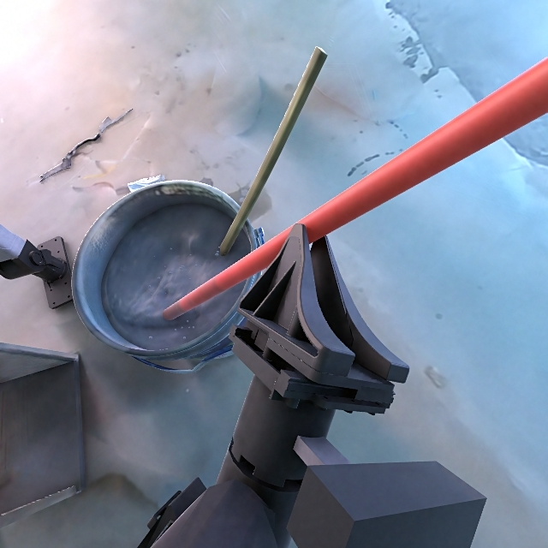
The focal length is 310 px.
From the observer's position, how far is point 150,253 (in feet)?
1.777

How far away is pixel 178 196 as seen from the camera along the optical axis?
55.3 centimetres

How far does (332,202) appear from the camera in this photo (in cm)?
21.3

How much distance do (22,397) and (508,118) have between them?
0.960 metres

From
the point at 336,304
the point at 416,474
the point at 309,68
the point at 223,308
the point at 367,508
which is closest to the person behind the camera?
the point at 367,508

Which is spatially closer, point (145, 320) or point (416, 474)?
point (416, 474)

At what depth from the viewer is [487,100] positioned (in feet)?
0.461

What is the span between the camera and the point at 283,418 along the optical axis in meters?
0.175

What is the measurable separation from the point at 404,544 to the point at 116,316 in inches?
19.51

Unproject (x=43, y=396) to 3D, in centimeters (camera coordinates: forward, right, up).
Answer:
(71.0, -52.8, -28.1)

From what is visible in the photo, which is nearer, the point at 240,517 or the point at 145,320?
the point at 240,517

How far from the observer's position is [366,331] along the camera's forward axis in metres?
0.198

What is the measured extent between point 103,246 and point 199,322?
0.724 ft

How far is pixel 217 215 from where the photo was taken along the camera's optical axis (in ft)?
1.820

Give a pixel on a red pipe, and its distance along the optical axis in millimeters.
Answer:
[407,174], 172 millimeters

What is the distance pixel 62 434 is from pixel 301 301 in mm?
769

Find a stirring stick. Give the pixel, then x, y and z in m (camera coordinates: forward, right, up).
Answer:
[302,87], at (0.326, 0.030, 0.196)

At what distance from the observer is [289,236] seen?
23.7cm

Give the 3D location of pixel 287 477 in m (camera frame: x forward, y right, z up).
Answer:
(0.175, 0.007, -0.115)
